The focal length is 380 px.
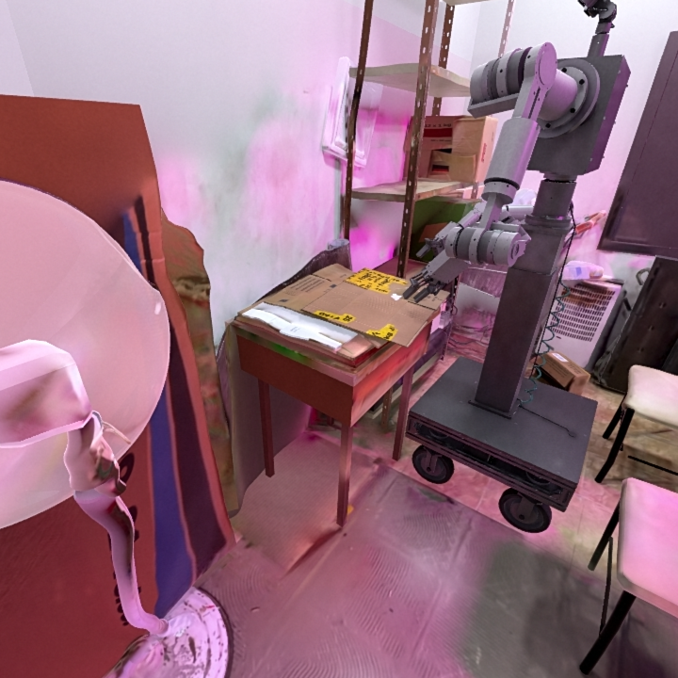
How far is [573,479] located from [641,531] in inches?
8.39

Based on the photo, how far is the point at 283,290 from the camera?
139.2 cm

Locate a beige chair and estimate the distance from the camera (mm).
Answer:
[644,401], 1635 mm

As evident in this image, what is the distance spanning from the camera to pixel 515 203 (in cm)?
233.1

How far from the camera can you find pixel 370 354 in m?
1.152

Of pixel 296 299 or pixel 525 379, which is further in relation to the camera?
pixel 525 379

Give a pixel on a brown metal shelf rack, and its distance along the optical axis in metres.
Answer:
[446, 81], 1.543 metres

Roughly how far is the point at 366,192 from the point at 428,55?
1.616 feet

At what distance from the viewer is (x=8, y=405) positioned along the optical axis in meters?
0.512

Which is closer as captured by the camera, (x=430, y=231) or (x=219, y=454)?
(x=219, y=454)

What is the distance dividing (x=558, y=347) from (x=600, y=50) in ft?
6.293

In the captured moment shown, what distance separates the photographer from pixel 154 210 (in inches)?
33.20

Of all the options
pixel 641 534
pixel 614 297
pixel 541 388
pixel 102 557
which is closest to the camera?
pixel 102 557

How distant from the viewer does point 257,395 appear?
1.581 metres

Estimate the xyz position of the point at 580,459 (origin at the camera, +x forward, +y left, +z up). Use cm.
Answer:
(134.2, -83.7, -41.9)

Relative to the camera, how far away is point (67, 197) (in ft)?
2.333

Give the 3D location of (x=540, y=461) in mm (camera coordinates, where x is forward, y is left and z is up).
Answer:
(1322, -687, -424)

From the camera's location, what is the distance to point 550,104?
35.55 inches

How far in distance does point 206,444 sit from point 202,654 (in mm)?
623

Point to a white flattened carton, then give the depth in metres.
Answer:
(326, 330), 1.184 metres

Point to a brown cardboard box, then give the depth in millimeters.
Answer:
(372, 317), 1232 millimeters
